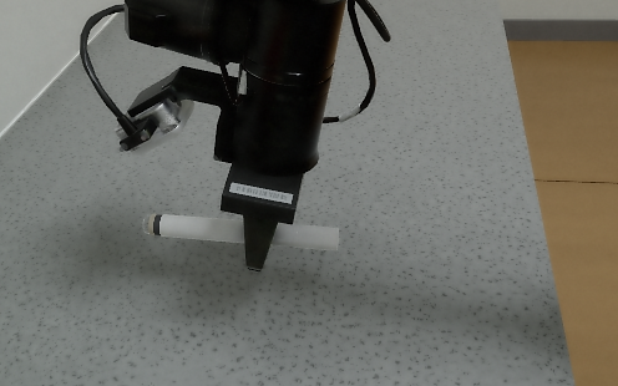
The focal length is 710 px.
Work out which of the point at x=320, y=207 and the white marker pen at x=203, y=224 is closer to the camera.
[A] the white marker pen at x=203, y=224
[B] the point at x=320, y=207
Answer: A
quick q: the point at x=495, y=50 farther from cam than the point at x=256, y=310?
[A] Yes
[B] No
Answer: A
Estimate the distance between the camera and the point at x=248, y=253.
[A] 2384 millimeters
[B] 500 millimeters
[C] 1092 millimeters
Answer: B
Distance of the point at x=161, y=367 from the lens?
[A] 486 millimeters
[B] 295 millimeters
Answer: A
